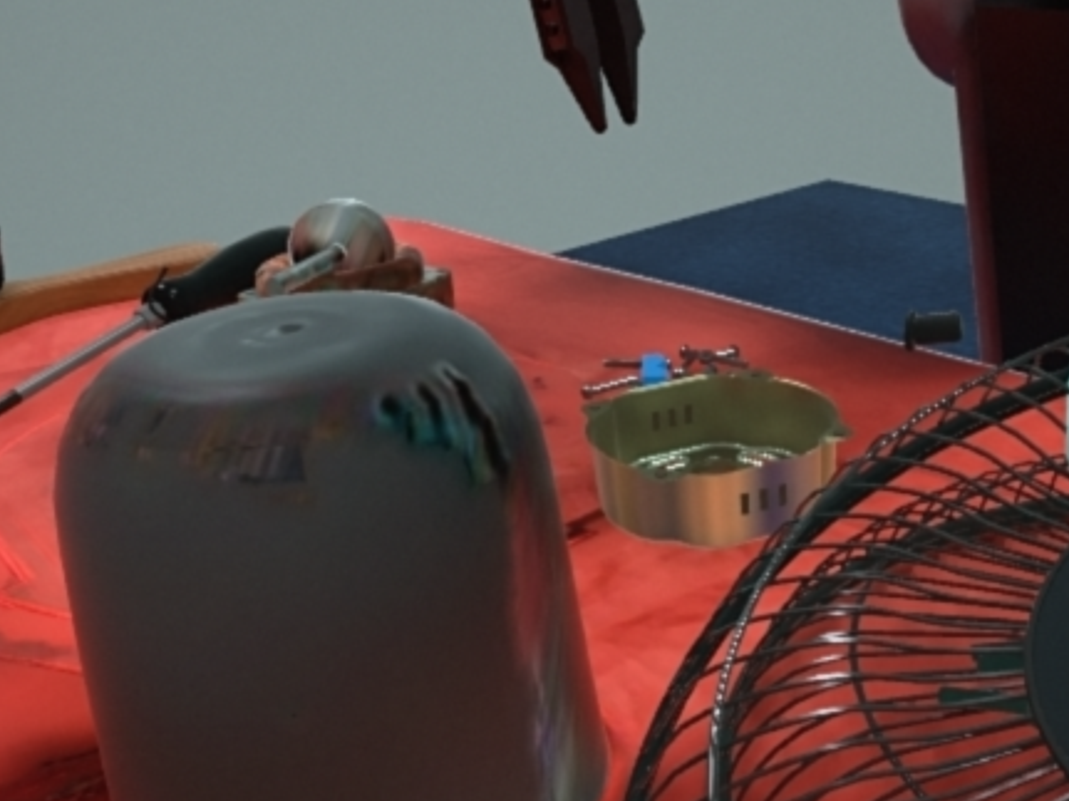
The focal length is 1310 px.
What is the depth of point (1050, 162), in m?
0.730
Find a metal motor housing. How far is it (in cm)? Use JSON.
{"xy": [690, 420], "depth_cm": 46.2}
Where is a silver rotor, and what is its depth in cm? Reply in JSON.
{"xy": [353, 229], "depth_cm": 56.4}
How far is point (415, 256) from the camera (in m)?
0.579
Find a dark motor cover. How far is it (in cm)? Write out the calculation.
Pixel: (410, 750)
Endpoints: (82, 669), (572, 571)
Span in pixels = sqrt((572 - 82)^2 + (669 - 571)^2) = 500 px
Actual span ≈ 9.8 cm
Depth = focal length * actual span / span in pixels = 1310 * 9.8 / 500 = 25.7 cm
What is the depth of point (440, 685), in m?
0.250
